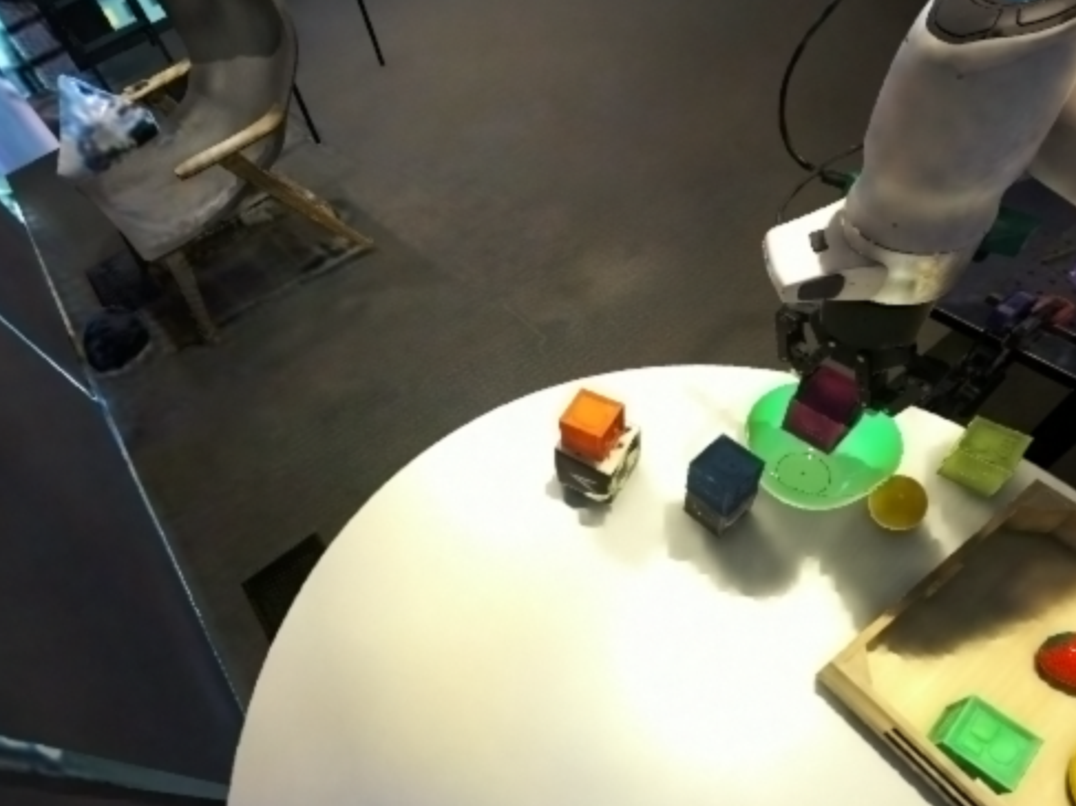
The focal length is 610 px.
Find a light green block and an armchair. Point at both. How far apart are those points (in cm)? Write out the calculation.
Light green block: at (990, 449), depth ≈ 64.5 cm
Armchair: at (215, 160), depth ≈ 181.2 cm
Offset across the image ≈ 159.9 cm
Depth offset = 181.2 − 64.5 = 116.7 cm
Straight-line distance = √(offset across the image² + depth offset²) = √(159.9² + 116.7²) = 198.0 cm
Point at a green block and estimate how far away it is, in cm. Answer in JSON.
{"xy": [988, 734], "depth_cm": 50.6}
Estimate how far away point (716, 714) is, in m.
0.603
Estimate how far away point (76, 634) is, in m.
1.012
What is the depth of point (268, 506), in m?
1.771
